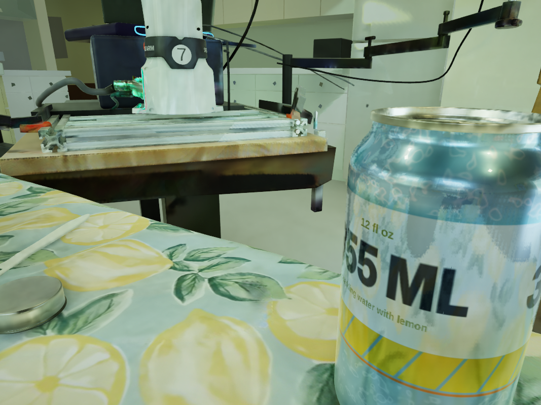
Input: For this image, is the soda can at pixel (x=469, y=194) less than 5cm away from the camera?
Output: no
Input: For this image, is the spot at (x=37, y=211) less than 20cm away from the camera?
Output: no
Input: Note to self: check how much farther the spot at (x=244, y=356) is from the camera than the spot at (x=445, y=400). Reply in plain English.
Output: Something like 6.8cm.
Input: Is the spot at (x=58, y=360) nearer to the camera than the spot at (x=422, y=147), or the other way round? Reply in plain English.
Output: The spot at (x=422, y=147) is closer to the camera.
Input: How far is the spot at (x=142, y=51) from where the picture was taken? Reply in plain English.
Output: About 89.4cm from the camera.
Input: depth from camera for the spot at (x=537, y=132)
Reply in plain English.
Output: Close to 9.6cm.
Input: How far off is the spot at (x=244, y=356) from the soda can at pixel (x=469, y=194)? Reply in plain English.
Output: About 13.4cm, straight-line.
